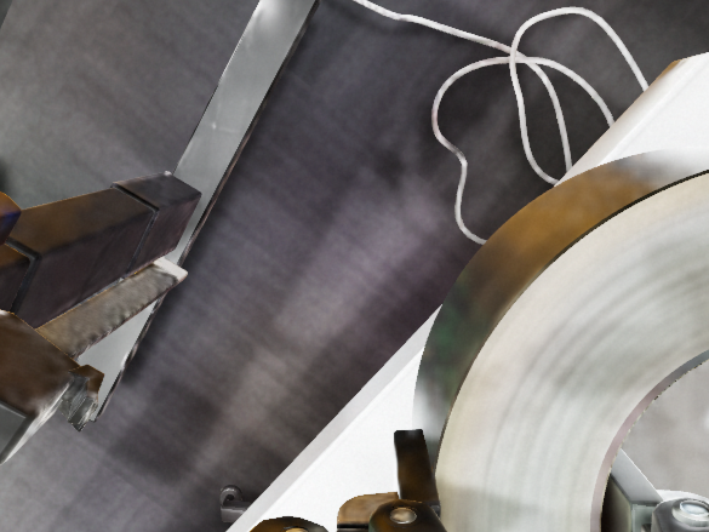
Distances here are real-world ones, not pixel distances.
line length pixel (x=76, y=22) to pixel (x=672, y=190): 36.5 in.
measured depth of pixel (x=584, y=446): 5.4 in.
farther target (pixel (x=76, y=22), pixel (x=672, y=190)): Pixel (x=76, y=22).
pixel (x=222, y=68)–pixel (x=119, y=432) distance: 20.9 in.
pixel (x=584, y=446) ↔ pixel (x=270, y=74) distance: 29.1 in.
pixel (x=222, y=68) depth (from camera): 35.6 in.
deeper object, pixel (x=119, y=432) vs pixel (x=270, y=74): Pixel (x=119, y=432).
distance camera to pixel (x=319, y=166): 36.3 in.
